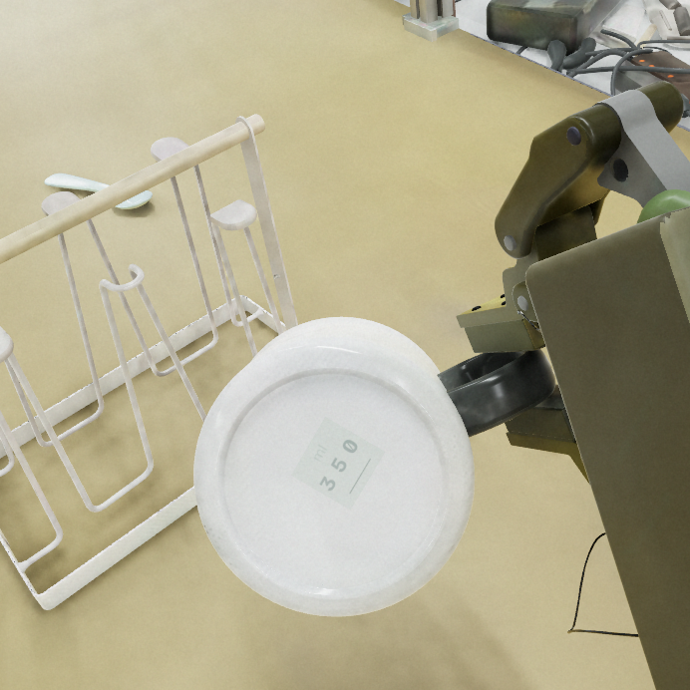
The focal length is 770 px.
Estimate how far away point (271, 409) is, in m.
0.236
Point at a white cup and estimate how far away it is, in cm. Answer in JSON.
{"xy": [330, 402], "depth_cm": 23.5}
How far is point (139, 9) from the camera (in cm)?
122.0
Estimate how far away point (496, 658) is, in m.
0.367
